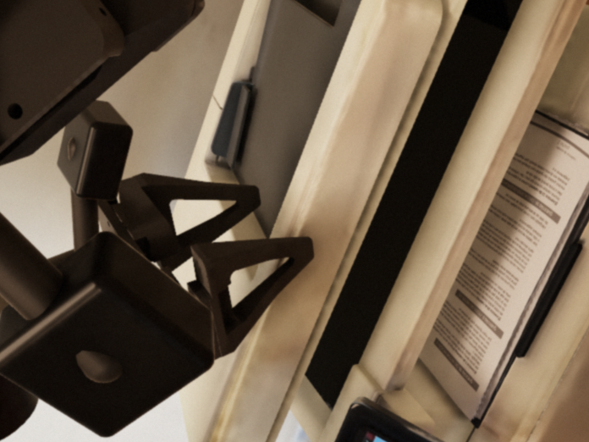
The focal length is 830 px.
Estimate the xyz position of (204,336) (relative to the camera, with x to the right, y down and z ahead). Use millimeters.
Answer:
(-23, 30, 215)

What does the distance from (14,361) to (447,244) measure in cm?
38.1

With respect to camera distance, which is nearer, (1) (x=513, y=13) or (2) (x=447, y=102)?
(1) (x=513, y=13)

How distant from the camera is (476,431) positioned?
1.933 ft

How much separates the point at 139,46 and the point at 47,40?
0.026 meters

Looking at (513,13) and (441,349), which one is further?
(441,349)

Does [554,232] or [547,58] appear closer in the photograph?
[547,58]

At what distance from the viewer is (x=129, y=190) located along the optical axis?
1.657ft

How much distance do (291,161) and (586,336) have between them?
231 millimetres

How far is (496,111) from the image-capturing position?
0.525 meters

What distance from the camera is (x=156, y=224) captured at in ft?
1.530

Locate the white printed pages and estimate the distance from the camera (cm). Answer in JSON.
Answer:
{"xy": [557, 252], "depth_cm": 55.0}

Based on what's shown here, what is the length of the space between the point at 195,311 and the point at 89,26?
0.077 m

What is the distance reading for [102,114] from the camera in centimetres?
42.2

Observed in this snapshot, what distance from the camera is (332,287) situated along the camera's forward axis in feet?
1.729

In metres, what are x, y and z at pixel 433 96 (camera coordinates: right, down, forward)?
(0.096, -0.086, 0.577)

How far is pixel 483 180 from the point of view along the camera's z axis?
1.729 feet

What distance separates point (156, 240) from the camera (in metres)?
0.463
